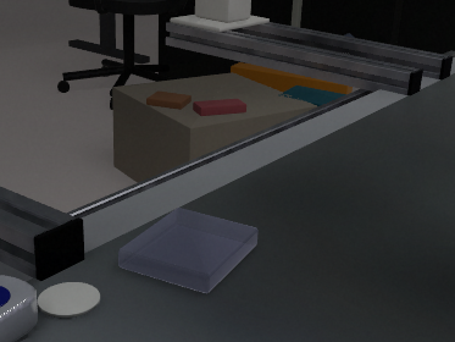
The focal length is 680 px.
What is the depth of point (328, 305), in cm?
35.6
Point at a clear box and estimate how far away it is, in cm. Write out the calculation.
Pixel: (189, 243)
Endpoints: (136, 235), (238, 262)
Size in the image = √((238 - 136)² + (262 - 235)²) = 106 px
Actual size ≈ 5.9 cm
Distance from the camera = focal length · actual size / size in the image = 680 · 5.9 / 106 = 37.8 cm
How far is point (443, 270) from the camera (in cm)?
40.1
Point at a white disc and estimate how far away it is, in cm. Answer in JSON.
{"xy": [61, 296], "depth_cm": 34.0}
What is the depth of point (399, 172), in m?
0.54
